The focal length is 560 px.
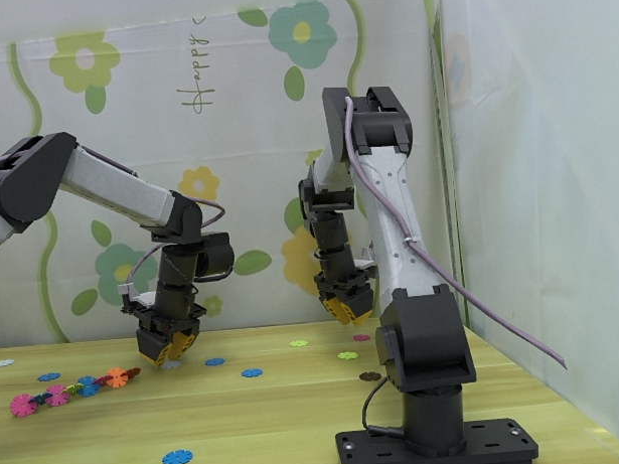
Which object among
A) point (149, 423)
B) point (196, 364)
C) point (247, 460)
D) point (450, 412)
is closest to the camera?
point (450, 412)

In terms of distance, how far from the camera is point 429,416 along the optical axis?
0.55 meters

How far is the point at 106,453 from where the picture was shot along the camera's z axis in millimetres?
657

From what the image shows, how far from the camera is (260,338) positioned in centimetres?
105.8

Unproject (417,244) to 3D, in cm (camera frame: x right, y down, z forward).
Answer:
(11.9, 1.3, 61.6)

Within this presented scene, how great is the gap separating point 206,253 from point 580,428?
58.1 cm

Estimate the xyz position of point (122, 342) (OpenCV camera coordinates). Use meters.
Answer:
(-0.357, 0.211, 1.084)

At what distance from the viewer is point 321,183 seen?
2.926 feet

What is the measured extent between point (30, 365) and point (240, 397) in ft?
1.40

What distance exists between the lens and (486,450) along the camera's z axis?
560 millimetres

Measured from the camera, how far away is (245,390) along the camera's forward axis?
0.82m

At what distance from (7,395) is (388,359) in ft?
2.02

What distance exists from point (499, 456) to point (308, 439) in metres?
0.22

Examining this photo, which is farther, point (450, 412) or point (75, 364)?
point (75, 364)

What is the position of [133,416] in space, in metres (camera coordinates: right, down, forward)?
(-0.233, 0.243, 0.753)

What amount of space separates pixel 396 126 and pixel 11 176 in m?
0.46

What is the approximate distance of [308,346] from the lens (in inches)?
39.14

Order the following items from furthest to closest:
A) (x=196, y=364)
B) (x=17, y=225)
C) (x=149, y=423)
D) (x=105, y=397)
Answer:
(x=196, y=364), (x=105, y=397), (x=149, y=423), (x=17, y=225)

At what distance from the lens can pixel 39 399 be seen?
79.0cm

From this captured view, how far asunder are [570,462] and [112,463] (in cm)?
49.0

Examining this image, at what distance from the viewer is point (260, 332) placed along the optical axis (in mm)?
1096

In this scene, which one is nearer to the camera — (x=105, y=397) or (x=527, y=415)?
(x=527, y=415)

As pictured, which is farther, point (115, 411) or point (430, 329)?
point (115, 411)
